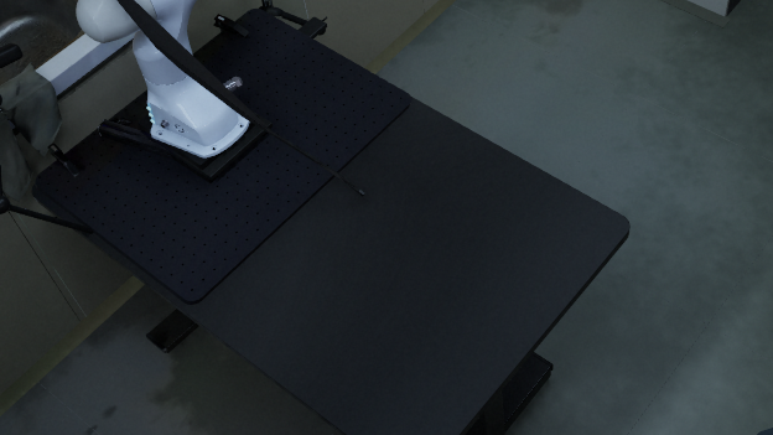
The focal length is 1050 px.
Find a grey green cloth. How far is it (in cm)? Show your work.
Location: (41, 109)
Edge pixels: (11, 79), (56, 132)
Size in pixels = √((56 − 11)² + (132 − 79)²) = 70 px
Actual size ≈ 15.1 cm
Depth = focal length × actual size / size in pixels = 1050 × 15.1 / 70 = 226.5 cm
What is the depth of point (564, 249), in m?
2.111
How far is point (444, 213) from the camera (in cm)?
218.1
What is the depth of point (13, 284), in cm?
250.0
